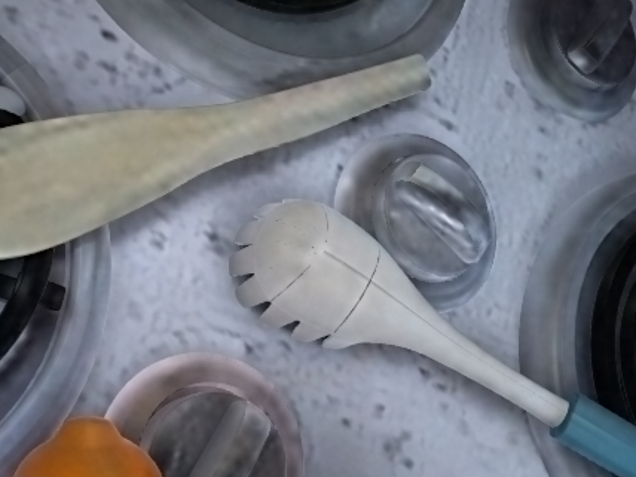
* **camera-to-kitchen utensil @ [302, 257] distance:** 26.0 cm
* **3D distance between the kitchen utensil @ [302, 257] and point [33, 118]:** 7.2 cm
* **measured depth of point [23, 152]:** 23.2 cm
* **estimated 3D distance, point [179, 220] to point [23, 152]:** 5.1 cm
